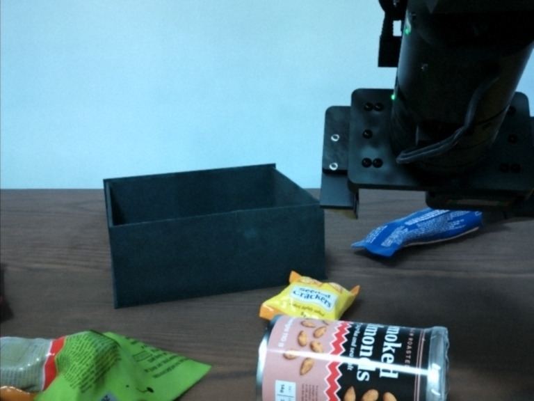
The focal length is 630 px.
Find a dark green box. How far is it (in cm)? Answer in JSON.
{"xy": [192, 236], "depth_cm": 56.8}
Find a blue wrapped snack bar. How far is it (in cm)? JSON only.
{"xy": [382, 239], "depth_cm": 65.8}
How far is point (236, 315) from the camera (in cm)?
54.2
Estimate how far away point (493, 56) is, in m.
0.257
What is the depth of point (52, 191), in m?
1.004
